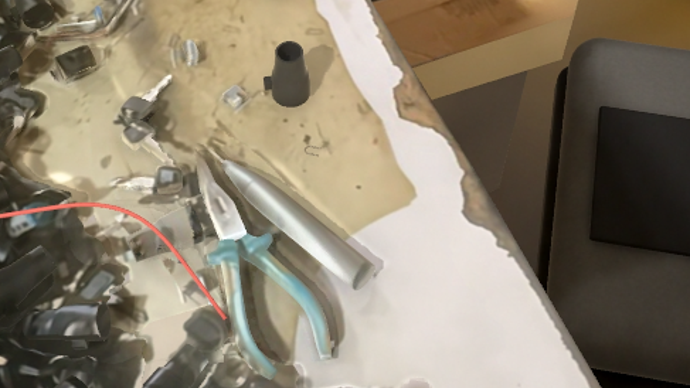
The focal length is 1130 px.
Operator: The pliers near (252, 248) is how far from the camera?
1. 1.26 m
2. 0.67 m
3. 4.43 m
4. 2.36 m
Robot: 2
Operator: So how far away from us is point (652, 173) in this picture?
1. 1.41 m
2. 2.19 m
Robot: 1
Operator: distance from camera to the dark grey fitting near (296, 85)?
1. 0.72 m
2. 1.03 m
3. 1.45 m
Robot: 1
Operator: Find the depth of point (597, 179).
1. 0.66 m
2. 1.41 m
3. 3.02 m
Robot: 2
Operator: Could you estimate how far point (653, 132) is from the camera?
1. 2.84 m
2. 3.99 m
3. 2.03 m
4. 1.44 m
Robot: 4
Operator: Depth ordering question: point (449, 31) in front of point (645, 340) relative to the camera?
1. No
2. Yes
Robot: 2
